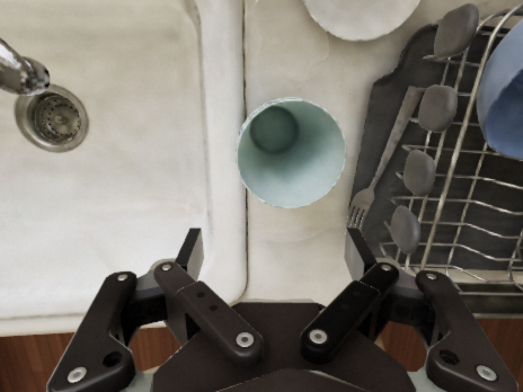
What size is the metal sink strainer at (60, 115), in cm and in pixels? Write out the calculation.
Physical size: about 7.5 cm
Endpoints: (41, 135), (73, 103)
Apparent size = sqrt((73 - 41)^2 + (135 - 103)^2) = 45 px
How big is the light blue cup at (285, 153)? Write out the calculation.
Physical size: about 9.1 cm
Endpoints: (235, 153), (346, 153)
Apparent size = 346 - 235 = 111 px
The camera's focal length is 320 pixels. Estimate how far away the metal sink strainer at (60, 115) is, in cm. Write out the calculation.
Depth = focal length * physical size / apparent size = 320 * 7.5 / 45 = 53.3 cm
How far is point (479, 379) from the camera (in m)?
0.10
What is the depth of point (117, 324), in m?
0.12
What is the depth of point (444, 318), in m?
0.12
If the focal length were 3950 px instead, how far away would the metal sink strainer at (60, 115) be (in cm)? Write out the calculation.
Depth = focal length * physical size / apparent size = 3950 * 7.5 / 45 = 658.3 cm
